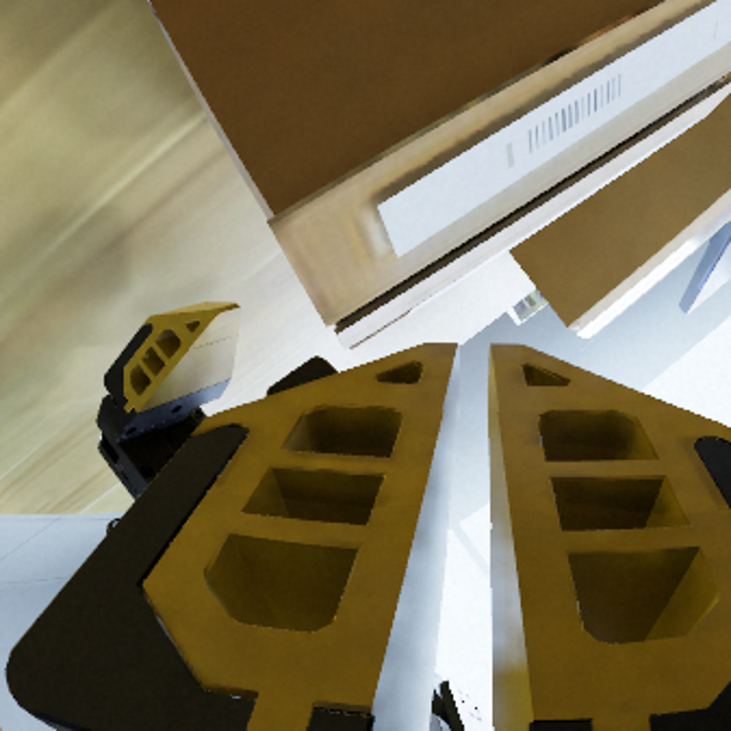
How much further from the camera does the spot at column 226, row 215 appear to be than the spot at column 53, row 217? Use a full sentence. The spot at column 226, row 215 is farther from the camera than the spot at column 53, row 217 by 6.8 cm.
Which is closest to the camera between the spot at column 181, row 428 and the spot at column 632, row 24? Use a full sentence. Between the spot at column 181, row 428 and the spot at column 632, row 24, the lens is nearest to the spot at column 632, row 24.
Is the spot at column 473, row 85 farther from the camera than the spot at column 287, row 287? Write 1 for yes and 0 for no. 0
How far off is the spot at column 35, row 469 from whoever took this picture? Use a full sentence. Looking through the camera, the spot at column 35, row 469 is about 47.6 cm away.
How far off is the spot at column 35, row 469 from the spot at column 226, row 215? Use a full sentence. The distance from the spot at column 226, row 215 to the spot at column 35, row 469 is 27.7 cm.
Using depth, how far is the spot at column 287, row 287 from the spot at column 473, row 85? Use a full sentence. The spot at column 287, row 287 and the spot at column 473, row 85 sit about 30.5 cm from each other.
